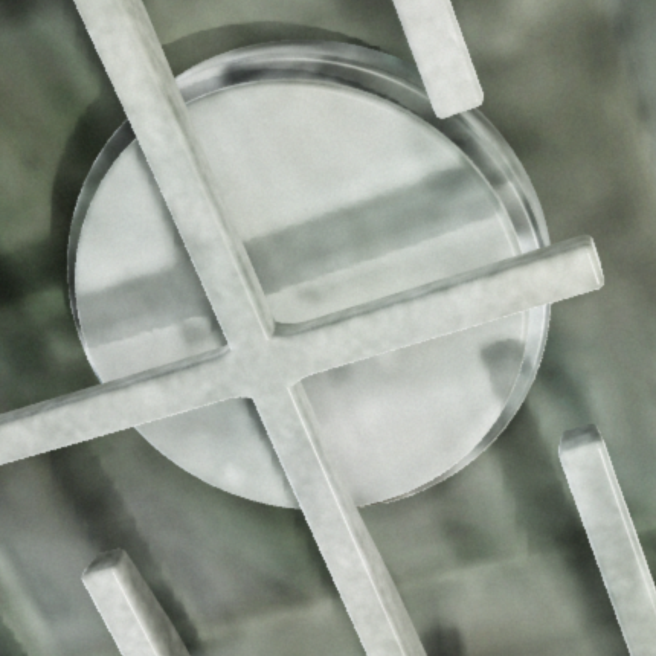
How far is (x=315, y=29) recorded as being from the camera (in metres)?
0.259

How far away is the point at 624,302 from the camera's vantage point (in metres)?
0.274

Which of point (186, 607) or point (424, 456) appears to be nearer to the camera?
point (424, 456)

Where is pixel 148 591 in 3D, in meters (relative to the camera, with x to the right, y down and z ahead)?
(-0.045, 0.067, 0.279)

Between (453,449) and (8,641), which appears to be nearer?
(453,449)

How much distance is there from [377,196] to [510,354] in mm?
50

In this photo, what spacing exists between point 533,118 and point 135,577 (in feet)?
0.491

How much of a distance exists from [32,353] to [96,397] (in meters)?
0.070

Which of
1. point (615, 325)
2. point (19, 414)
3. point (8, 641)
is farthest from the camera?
point (8, 641)

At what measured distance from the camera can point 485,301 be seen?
0.221m

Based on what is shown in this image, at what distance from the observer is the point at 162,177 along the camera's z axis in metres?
0.223

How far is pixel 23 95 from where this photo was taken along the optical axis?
27.8 centimetres

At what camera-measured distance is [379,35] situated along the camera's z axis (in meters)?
0.258

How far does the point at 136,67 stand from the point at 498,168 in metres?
0.086

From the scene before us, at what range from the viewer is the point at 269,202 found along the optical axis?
0.830 feet

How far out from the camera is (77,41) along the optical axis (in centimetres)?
27.0

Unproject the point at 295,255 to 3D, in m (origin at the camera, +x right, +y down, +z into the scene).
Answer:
(-0.008, -0.017, 0.257)

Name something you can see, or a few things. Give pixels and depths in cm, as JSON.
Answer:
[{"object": "stove grate", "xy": [284, 353], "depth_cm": 23.4}]
